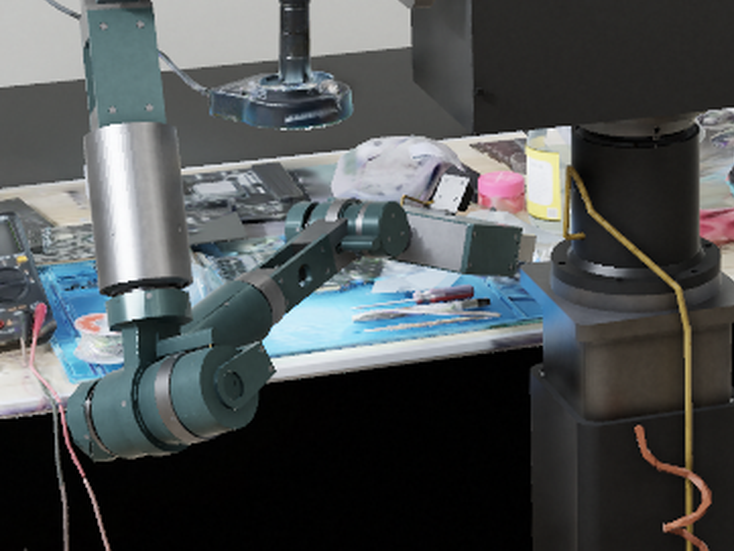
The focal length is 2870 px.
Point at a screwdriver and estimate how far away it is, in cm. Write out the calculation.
Pixel: (442, 293)
Opposite edges: (352, 307), (473, 290)
Apparent size = √((473 - 352)² + (307 - 290)²) = 122 px
True size ≈ 11.4 cm
Distance from the camera = focal length × true size / apparent size = 2870 × 11.4 / 122 = 268.2 cm
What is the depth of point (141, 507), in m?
3.173
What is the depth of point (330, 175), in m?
3.003
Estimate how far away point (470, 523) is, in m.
3.325
